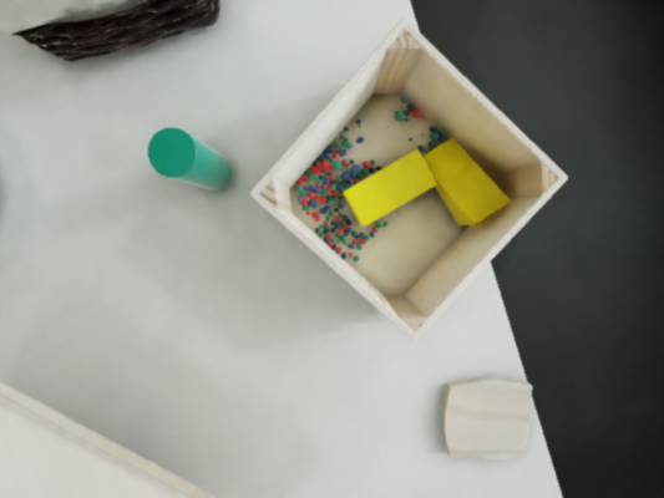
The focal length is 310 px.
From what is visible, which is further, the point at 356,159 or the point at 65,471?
the point at 356,159

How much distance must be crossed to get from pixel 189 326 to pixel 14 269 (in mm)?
146

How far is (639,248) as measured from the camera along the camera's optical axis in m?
0.49

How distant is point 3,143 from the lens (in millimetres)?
243

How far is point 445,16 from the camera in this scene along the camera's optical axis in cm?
46.9

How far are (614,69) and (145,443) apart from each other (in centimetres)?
76.4

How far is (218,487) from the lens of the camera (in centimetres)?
26.0

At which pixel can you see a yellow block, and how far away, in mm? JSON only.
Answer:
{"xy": [477, 203], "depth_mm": 207}

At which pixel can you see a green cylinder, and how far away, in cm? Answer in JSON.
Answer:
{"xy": [199, 171], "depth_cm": 19.1}

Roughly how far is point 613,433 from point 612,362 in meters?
0.12

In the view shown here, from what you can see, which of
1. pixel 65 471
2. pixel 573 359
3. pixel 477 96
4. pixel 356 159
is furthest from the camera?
pixel 573 359

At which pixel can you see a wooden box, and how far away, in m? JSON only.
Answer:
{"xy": [419, 269], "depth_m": 0.240}

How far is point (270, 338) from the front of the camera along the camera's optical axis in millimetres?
250

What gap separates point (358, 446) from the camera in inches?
10.04

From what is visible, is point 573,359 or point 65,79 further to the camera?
point 573,359

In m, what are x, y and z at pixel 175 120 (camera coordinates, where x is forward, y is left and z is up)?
(0.239, 0.121, 0.099)

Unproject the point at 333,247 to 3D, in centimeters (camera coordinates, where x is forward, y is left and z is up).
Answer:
(23.7, -0.1, 0.1)

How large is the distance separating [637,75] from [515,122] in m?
0.20

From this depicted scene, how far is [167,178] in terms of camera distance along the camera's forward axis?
0.795 feet

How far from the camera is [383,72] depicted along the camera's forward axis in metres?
0.20
